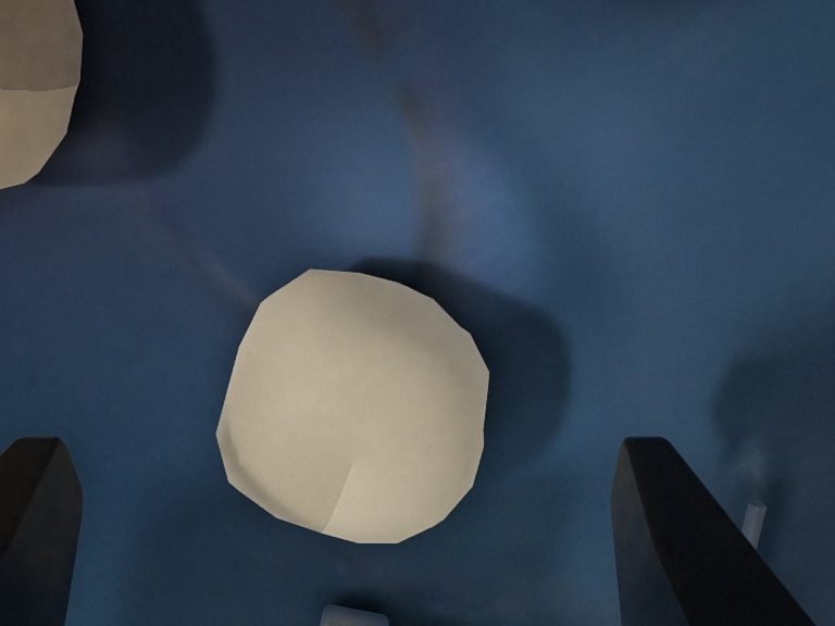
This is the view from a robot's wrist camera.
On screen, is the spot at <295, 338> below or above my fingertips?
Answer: above
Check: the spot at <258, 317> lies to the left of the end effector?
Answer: yep
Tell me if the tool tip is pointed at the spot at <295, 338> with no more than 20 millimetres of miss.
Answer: yep
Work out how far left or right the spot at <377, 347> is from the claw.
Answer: 3 millimetres to the right
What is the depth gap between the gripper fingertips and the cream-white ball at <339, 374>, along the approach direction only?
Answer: 6 millimetres
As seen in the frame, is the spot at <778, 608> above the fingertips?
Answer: nope
